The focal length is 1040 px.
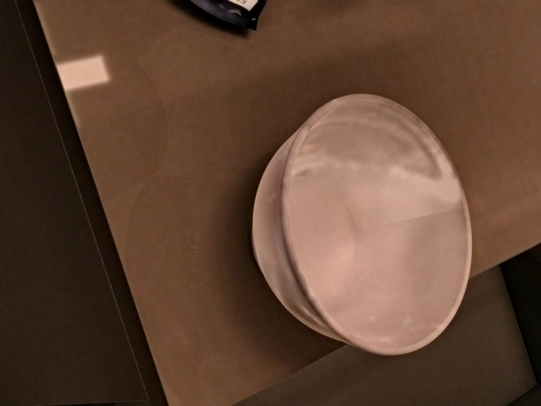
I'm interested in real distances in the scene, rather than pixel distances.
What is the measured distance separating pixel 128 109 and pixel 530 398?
0.627 m

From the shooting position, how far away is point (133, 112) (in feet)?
1.696

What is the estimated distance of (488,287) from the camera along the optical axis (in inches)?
40.07

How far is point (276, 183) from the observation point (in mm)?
486

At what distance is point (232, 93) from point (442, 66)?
0.581ft

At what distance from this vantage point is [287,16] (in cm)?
59.4

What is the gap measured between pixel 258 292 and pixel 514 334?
0.550 m

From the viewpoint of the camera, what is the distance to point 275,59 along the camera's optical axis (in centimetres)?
58.3

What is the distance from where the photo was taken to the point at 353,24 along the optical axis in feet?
2.061

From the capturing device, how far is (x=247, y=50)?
57.1 centimetres

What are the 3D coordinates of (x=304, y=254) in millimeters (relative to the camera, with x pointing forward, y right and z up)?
(559, 18, -28)

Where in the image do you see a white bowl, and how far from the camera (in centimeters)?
(356, 263), 57.4 centimeters

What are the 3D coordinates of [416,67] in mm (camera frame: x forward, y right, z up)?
(657, 92, 86)

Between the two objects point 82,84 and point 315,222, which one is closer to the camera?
point 82,84

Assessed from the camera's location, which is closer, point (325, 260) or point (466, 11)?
point (325, 260)

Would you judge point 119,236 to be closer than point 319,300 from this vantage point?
Yes

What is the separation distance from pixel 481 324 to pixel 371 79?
0.442 meters

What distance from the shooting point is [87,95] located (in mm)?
502
